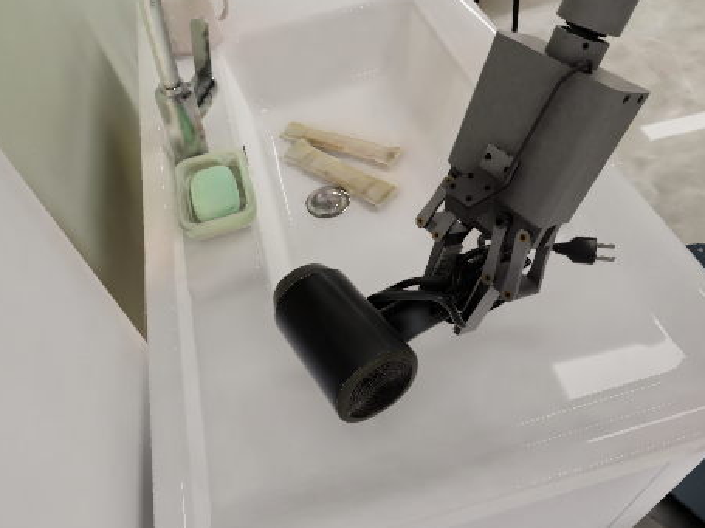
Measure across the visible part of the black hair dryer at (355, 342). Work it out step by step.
Physical size ≈ 13.0 cm
Opposite edges: (272, 296), (416, 376)
Size in pixels = √((416 − 272)² + (376 − 296)²) = 165 px
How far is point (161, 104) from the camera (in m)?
0.643
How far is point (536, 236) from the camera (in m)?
0.380
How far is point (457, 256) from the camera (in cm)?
45.0
